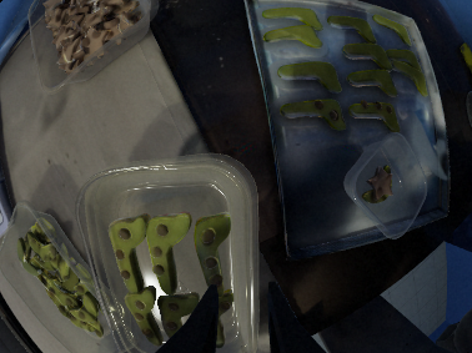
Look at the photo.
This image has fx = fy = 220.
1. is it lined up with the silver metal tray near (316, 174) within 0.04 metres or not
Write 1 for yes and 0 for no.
0
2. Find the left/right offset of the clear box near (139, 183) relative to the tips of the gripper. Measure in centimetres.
left: 7.9 centimetres
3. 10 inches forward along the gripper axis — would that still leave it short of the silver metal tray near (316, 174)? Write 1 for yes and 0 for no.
0
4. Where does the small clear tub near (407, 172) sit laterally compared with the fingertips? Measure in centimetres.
right: 18.5 centimetres
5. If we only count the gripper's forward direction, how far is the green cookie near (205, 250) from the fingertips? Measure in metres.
0.045 metres
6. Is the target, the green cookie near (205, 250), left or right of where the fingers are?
left
